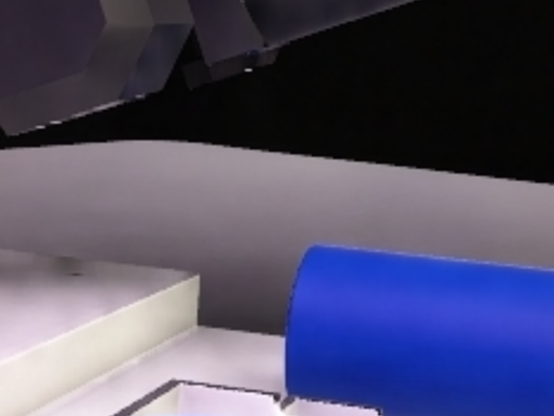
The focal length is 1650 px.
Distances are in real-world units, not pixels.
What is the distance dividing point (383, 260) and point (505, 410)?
37 millimetres

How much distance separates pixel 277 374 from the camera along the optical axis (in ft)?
1.165

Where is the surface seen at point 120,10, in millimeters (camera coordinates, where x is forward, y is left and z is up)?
(246, 23, 29)

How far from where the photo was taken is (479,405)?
302 mm

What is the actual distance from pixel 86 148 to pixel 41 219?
0.308m

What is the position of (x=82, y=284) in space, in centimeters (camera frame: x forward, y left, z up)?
(37.0, 4.4, -1.7)

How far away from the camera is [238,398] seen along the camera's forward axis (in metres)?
0.249

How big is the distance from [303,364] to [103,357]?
5.0 cm

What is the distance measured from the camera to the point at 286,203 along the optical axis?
731 mm

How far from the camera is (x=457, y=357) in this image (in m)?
0.300

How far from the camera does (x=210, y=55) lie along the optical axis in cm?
31.3

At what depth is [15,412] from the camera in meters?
0.294

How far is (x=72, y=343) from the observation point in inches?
12.54

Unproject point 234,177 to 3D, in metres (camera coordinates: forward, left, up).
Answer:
(0.827, 0.021, 0.015)

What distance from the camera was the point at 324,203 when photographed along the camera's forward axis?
0.742 metres
